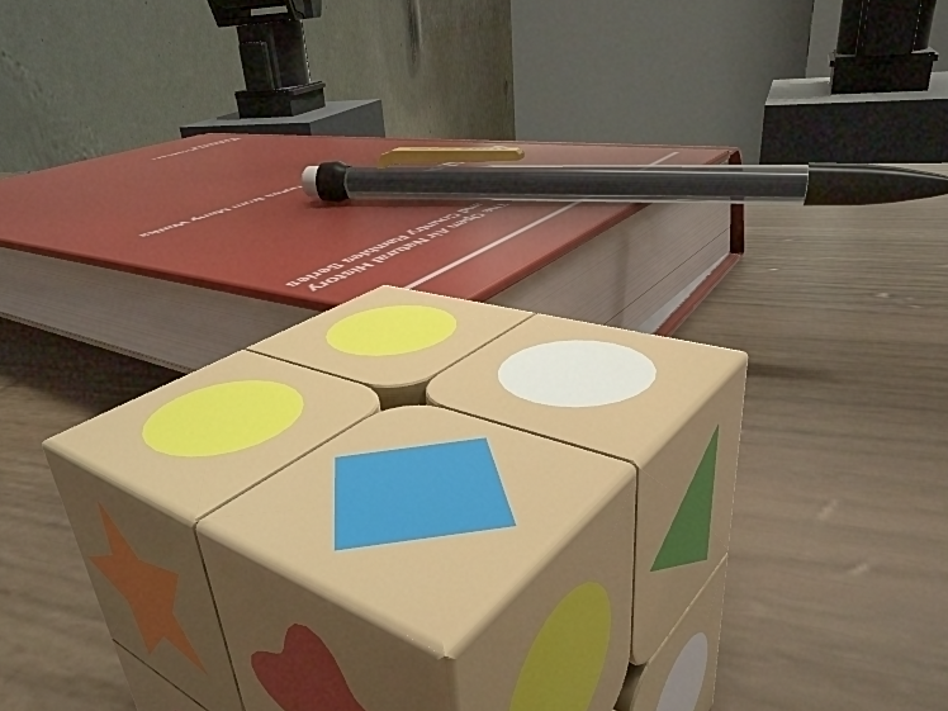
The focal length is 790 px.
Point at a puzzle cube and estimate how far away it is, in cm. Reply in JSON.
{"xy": [439, 648], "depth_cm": 4.6}
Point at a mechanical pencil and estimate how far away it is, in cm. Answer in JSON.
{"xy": [657, 179], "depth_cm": 17.4}
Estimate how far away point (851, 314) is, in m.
0.206
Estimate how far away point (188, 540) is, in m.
0.062
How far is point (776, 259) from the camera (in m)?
0.250
